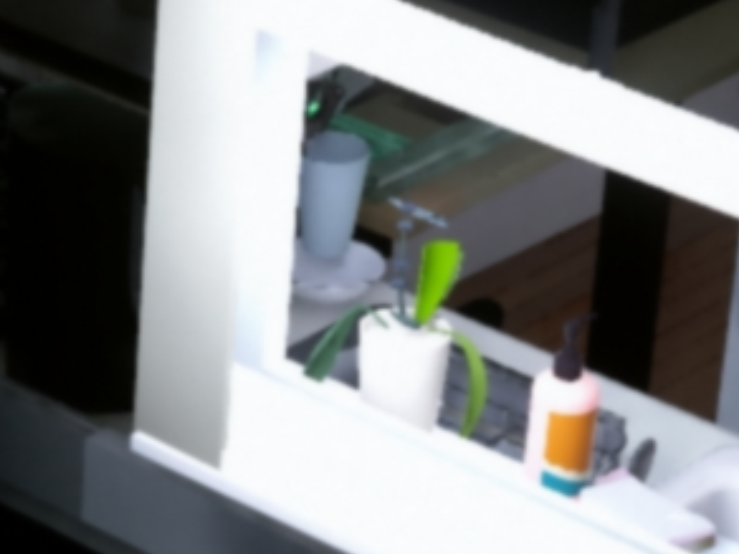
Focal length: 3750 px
- What depth would a depth sensor at the camera report for the pink soap bottle at 565,471 in metres? Round it. Use a full sentence.
- From the lens, the pink soap bottle at 565,471 is about 3.4 meters away.
- How far is the potted plant at 416,375 from where the picture was taken in metres? Round it. Use a full sentence.
- In camera coordinates, the potted plant at 416,375 has a depth of 3.5 meters.
- Depth estimate for the surface at 646,246, please. [metres] Round it. Use a full sentence.
- The camera sees the surface at 646,246 at a depth of 5.7 meters.
- Estimate how far from the lens the surface at 79,535 is. [metres] Round it. Use a full sentence.
- The surface at 79,535 sits 3.9 meters from the camera.
